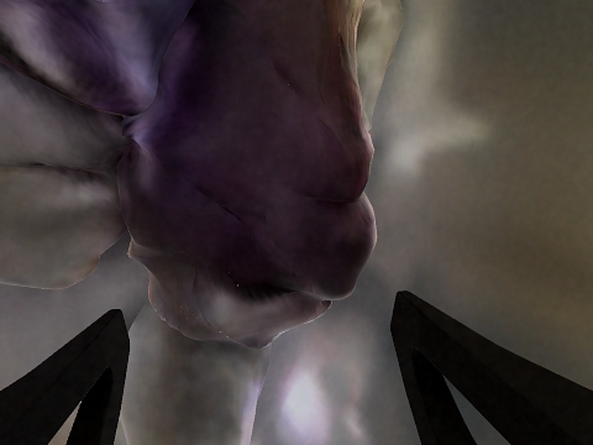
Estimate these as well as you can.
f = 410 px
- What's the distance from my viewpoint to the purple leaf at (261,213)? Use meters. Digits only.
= 0.101
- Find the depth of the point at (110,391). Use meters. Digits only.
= 0.096
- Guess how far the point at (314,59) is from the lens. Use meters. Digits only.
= 0.091
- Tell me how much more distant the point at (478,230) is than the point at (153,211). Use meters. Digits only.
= 0.022
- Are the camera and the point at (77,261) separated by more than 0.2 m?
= Nope
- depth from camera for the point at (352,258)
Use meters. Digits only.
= 0.110
